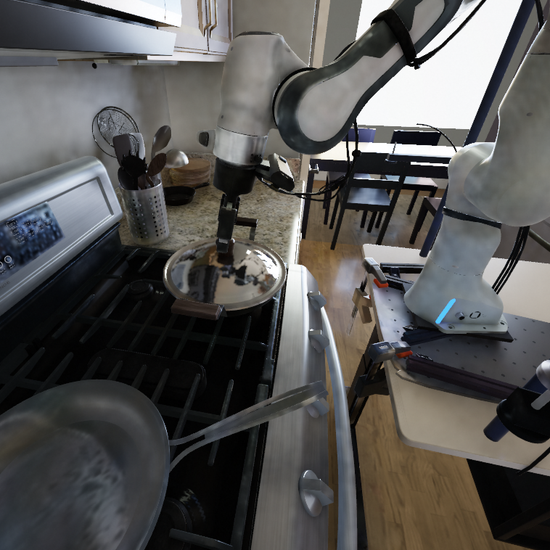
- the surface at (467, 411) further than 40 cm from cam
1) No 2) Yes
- 2
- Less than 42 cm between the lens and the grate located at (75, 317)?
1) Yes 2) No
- 2
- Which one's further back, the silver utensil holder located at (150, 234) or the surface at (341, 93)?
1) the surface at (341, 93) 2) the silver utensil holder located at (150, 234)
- 2
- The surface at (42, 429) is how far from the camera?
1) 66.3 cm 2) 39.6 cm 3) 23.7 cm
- 2
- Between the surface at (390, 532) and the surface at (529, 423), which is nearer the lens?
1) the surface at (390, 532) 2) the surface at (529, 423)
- 2
